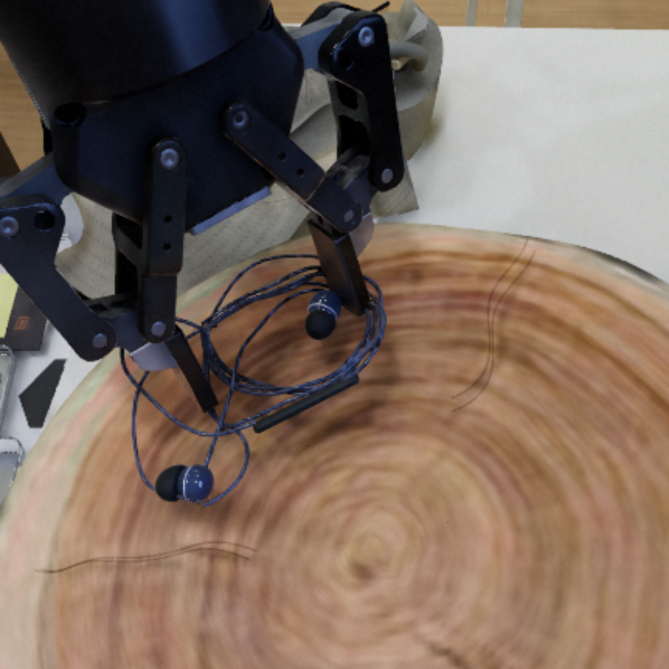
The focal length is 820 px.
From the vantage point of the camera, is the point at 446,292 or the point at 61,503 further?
the point at 446,292

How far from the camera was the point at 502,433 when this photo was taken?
32.1 cm

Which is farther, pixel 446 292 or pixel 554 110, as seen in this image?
pixel 554 110

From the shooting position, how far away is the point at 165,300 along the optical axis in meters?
0.270

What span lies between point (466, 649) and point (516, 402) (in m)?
0.103

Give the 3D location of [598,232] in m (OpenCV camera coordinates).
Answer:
(0.152, -0.058, 0.477)

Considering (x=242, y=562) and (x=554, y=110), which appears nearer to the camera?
(x=242, y=562)

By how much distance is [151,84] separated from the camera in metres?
0.217

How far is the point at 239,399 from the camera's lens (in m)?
0.338

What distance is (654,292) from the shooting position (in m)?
0.358

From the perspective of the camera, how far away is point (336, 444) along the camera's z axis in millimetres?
323

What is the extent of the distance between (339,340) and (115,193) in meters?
0.132

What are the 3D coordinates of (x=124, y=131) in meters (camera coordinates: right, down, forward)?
(-0.060, -0.058, 0.243)

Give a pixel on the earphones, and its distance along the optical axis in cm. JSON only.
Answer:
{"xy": [329, 306], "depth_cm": 32.5}

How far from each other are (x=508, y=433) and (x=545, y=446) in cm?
1.5

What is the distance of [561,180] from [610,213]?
38 millimetres

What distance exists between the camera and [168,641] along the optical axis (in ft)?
0.928

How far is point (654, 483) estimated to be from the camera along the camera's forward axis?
0.987 ft
